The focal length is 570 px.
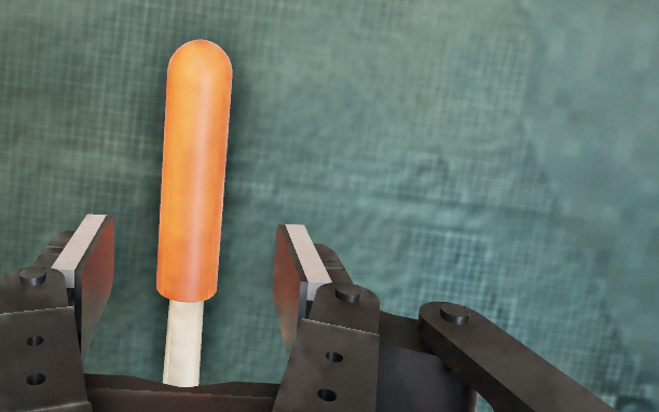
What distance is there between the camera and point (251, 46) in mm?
168

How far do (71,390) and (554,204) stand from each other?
0.557ft

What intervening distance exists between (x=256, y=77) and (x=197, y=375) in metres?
0.096

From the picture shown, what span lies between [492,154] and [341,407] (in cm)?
13.3

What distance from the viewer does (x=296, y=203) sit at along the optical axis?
187 millimetres

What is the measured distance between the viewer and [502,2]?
0.588 feet

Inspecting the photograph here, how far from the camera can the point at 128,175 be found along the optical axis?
0.172 meters

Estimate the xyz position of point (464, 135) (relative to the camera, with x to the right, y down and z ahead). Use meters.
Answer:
(0.040, -0.023, 0.191)

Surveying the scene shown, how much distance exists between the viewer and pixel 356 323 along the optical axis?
0.109 m

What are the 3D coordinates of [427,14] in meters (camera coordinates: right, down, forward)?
(0.028, -0.058, 0.176)

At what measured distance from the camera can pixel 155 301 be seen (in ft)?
0.617

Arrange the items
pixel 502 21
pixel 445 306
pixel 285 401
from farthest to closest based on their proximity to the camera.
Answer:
1. pixel 502 21
2. pixel 445 306
3. pixel 285 401

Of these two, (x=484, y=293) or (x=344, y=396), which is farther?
(x=484, y=293)

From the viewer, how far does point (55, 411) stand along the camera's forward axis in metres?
0.063

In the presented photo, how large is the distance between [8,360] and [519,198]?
16.5 cm

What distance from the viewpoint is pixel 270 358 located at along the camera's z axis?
203 mm

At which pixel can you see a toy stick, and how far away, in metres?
(198, 115), 0.152 metres

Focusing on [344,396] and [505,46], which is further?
[505,46]
